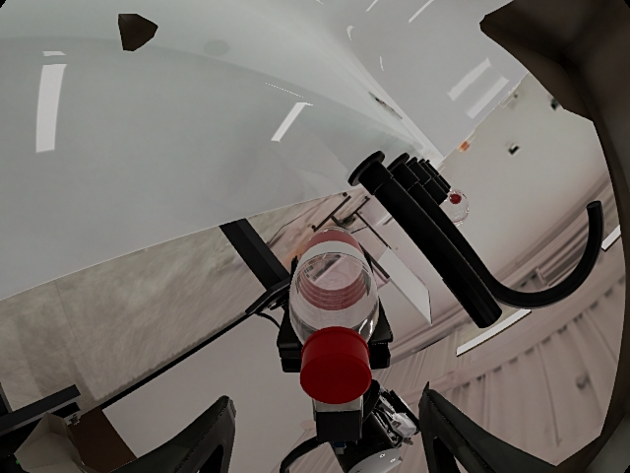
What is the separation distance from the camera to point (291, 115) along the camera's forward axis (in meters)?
0.101

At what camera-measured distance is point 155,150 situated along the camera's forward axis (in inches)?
2.59

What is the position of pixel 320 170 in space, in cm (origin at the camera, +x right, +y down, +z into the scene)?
(0.4, -4.4, 17.6)

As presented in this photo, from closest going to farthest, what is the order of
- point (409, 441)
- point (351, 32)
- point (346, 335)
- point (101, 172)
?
point (101, 172) → point (346, 335) → point (409, 441) → point (351, 32)

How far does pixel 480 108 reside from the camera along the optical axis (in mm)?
816

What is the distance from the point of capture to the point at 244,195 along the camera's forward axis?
0.130 meters

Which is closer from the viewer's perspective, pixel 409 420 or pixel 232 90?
pixel 232 90

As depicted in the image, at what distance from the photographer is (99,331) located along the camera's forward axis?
126.2cm

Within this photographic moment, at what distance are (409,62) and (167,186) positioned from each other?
1.033 m

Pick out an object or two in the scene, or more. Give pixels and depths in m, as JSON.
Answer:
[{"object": "empty bottle", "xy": [336, 299], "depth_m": 0.138}, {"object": "black bathtub fixture", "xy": [377, 175], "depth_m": 0.231}]

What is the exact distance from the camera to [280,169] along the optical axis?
0.135 metres

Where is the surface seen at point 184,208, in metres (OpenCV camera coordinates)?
(-0.054, -0.012, 0.101)

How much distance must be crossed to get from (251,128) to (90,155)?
5.7 centimetres

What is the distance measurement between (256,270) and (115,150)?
59.6 cm

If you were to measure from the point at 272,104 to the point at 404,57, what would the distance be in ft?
3.254

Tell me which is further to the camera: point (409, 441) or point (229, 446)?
point (409, 441)

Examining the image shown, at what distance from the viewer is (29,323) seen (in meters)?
0.655

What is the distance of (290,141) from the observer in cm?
11.8
